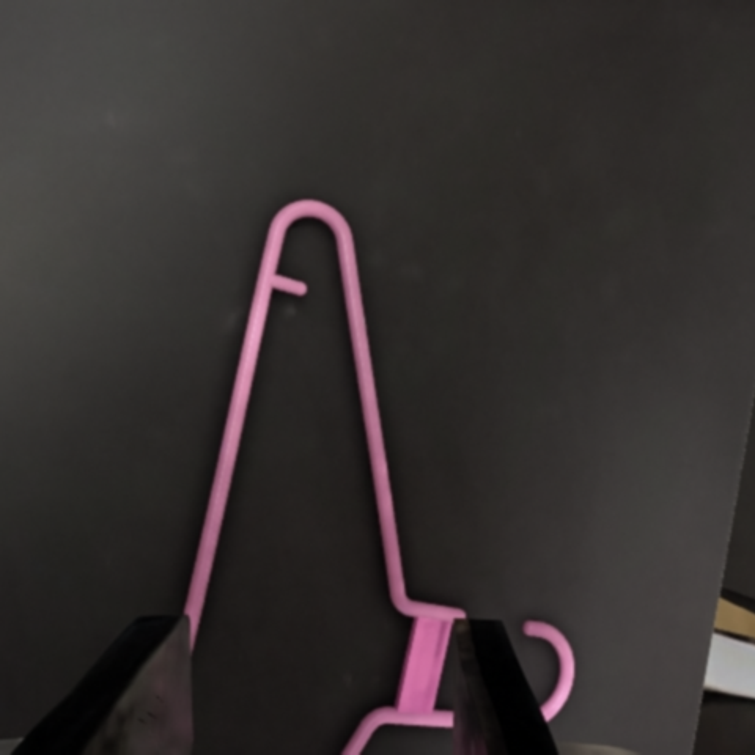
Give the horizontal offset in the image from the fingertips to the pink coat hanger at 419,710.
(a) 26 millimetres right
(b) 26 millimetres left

a

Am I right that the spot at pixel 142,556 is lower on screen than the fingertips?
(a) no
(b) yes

a

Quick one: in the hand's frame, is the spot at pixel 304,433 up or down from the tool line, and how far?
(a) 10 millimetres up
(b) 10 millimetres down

a

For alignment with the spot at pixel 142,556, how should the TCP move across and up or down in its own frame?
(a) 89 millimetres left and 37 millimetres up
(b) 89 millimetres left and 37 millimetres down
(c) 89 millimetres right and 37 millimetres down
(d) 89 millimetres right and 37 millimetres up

b

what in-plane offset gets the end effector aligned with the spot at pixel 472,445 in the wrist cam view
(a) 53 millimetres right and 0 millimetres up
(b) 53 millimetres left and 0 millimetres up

a

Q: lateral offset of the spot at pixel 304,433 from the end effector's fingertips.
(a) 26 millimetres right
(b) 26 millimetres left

b

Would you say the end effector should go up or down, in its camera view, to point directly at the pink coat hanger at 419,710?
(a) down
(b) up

a

